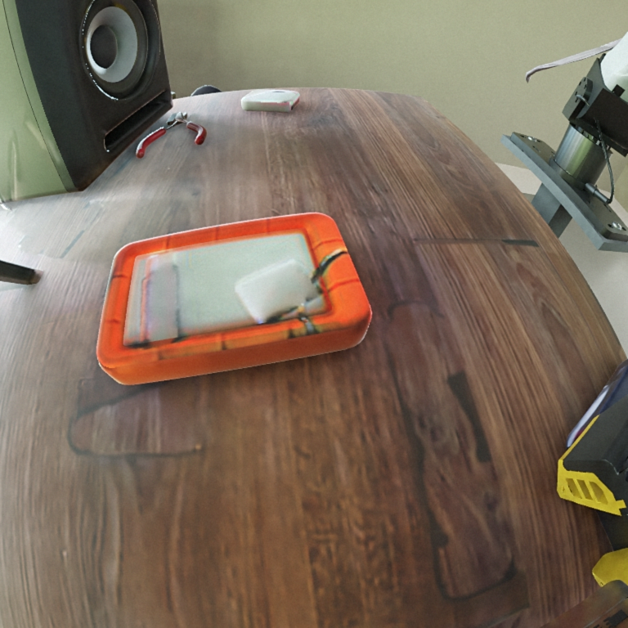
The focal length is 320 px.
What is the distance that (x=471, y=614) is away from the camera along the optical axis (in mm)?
79

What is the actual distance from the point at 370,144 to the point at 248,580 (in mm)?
338

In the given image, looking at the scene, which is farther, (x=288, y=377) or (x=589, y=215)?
(x=589, y=215)

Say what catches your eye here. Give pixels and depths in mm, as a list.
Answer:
- orange hard drive (232, 276): 147 mm
- red-handled pliers (178, 121): 294 mm
- small white case (261, 98): 308 mm

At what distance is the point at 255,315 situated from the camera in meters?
0.14

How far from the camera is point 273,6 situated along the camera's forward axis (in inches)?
40.31

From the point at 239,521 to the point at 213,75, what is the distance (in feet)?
6.19

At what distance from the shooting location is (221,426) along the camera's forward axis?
12.6 cm

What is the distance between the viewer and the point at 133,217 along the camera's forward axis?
0.663ft

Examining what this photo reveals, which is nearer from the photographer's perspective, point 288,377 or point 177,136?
point 288,377

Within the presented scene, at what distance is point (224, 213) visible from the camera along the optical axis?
205mm

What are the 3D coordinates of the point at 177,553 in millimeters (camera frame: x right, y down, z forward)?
(-55, 97, 93)

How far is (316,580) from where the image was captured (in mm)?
92

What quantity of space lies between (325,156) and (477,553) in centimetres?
29.6

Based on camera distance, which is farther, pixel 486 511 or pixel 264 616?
pixel 486 511

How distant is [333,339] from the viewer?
134mm

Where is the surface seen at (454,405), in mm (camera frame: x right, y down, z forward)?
(67, 43, 136)

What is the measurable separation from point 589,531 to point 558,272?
0.608ft
